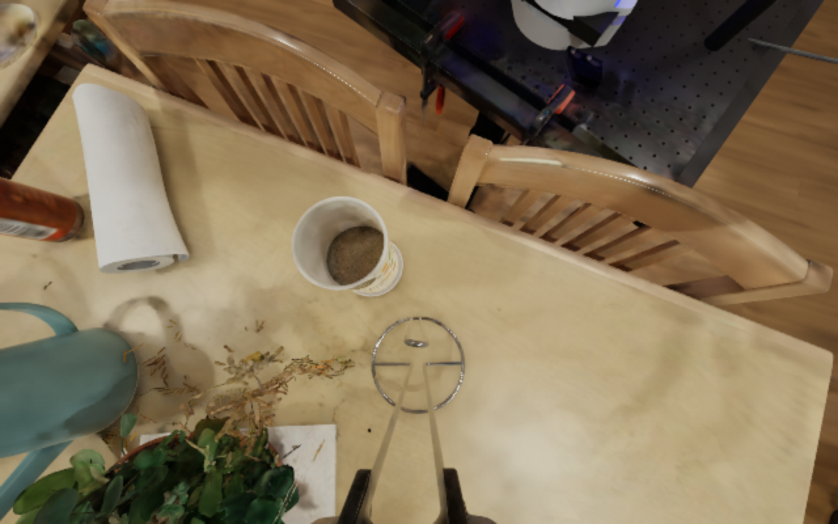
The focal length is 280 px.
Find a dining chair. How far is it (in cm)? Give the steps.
Position in the image: (638, 193)
Opposite edges: (462, 153), (821, 293)
Apparent size = √((821 - 462)² + (293 - 153)²) = 385 px
Physical size ≈ 46.4 cm
Depth = focal length × physical size / apparent size = 280 × 46.4 / 385 = 33.7 cm
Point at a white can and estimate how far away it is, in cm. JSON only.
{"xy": [334, 235], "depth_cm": 33.8}
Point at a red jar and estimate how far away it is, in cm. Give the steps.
Position in the image: (28, 206)
Opposite edges: (35, 240), (44, 190)
Apparent size = √((44 - 35)² + (240 - 190)²) = 51 px
Physical size ≈ 7.5 cm
Depth = focal length × physical size / apparent size = 280 × 7.5 / 51 = 41.2 cm
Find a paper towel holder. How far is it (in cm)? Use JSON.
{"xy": [432, 421], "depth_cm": 19.3}
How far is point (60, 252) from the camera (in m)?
0.43
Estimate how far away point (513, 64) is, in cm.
42.7
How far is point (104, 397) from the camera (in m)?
0.36
